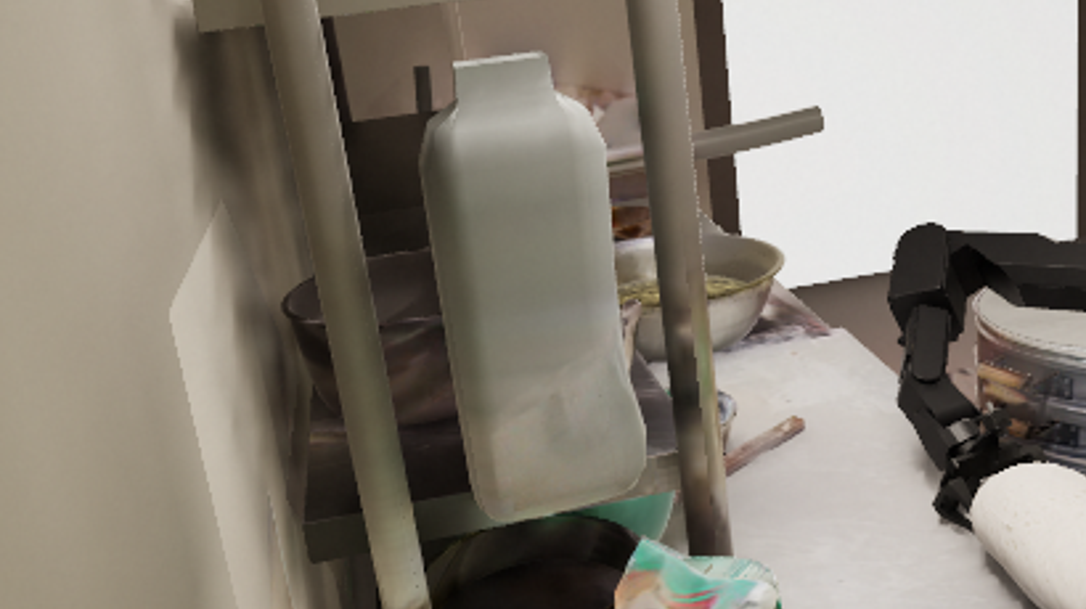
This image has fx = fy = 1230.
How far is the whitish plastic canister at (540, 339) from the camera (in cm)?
99.6
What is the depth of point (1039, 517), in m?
1.345
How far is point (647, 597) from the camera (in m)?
0.961
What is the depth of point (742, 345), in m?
2.270
